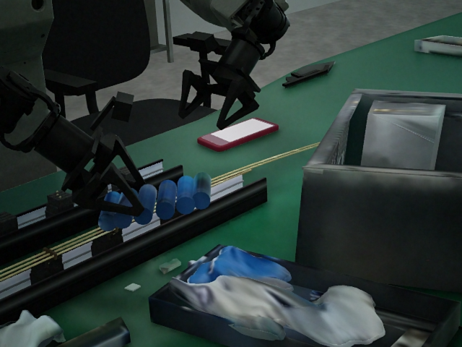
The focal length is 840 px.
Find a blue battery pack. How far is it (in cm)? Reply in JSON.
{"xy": [197, 191], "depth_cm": 110.3}
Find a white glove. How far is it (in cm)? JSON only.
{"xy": [255, 311], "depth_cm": 100.4}
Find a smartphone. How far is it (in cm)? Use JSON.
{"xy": [263, 127], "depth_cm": 173.8}
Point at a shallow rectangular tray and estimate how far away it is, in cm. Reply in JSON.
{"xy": [433, 47], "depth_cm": 227.6}
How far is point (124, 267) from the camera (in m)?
1.197
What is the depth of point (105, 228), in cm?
109.8
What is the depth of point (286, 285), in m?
1.076
